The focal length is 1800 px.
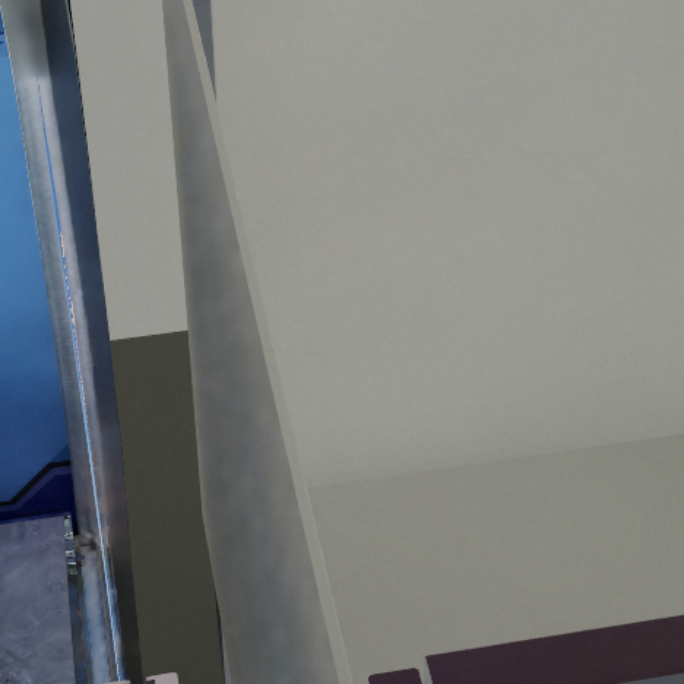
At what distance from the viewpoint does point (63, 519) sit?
7.939ft

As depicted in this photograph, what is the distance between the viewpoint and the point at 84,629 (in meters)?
2.353

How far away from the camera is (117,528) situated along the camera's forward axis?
2.423 metres

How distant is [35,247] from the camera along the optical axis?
6.955 ft

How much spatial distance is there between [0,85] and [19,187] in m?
0.144

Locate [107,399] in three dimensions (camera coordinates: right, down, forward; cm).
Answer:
(-29.3, 7.1, 225.7)

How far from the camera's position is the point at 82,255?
6.836 feet

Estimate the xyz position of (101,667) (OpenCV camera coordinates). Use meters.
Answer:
(-0.304, 0.409, 2.299)

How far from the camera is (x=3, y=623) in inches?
90.24

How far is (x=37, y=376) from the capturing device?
2.266m

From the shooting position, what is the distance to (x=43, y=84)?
6.238 feet

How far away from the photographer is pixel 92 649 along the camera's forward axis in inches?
91.29

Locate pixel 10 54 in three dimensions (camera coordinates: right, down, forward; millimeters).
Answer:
(-346, -300, 1868)
